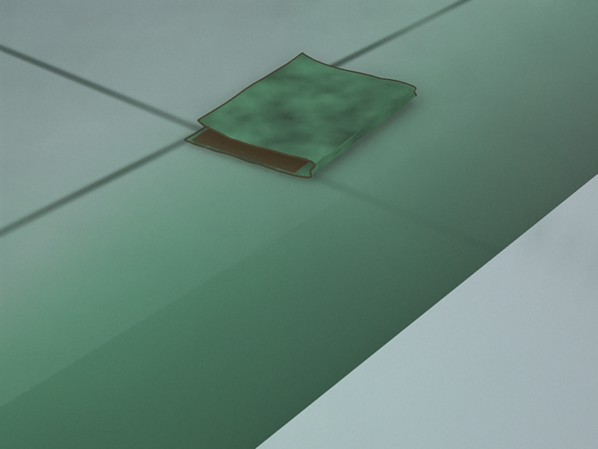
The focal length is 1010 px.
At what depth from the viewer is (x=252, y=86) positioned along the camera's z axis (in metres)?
0.360

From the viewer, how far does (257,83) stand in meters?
0.362

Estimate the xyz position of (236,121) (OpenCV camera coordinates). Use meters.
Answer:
(-0.021, -0.035, 0.342)

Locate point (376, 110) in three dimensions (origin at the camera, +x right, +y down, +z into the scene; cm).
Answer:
(2.7, -3.9, 34.5)

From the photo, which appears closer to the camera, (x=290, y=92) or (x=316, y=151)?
(x=316, y=151)

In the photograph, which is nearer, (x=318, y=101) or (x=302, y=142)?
(x=302, y=142)

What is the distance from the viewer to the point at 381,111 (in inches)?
13.55

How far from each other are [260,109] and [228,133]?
20 mm

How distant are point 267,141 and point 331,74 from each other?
5.4 centimetres

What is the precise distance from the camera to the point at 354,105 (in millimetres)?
349

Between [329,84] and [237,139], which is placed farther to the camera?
[329,84]

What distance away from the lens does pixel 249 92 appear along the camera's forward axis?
0.357 m

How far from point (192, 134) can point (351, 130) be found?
0.178ft

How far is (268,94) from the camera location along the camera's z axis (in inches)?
14.10

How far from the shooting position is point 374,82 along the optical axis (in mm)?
363

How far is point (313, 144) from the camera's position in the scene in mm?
326

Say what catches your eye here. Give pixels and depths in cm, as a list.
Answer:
- folded green sheet (268,133): 33.5 cm
